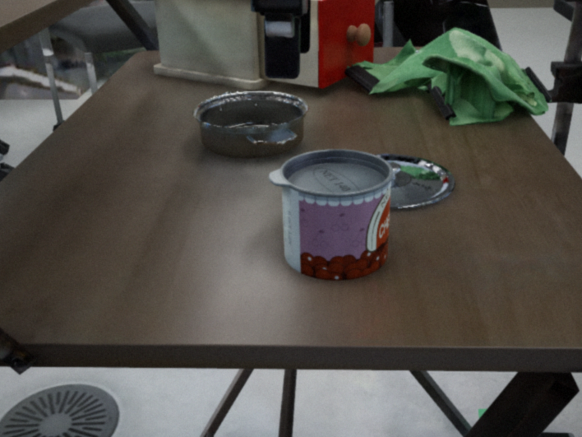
the point at (71,267) to the metal pot at (235,120) straight line:
259 millimetres
depth to the point at (20,185):
524 millimetres
the metal pot at (235,120) depth (from camera):
627 millimetres
depth at the point at (564,213):
457 millimetres
how much farther the green towel at (493,79) is than the point at (120,201):
114 millimetres
range the green towel at (493,79) to the point at (20,185):
413 millimetres
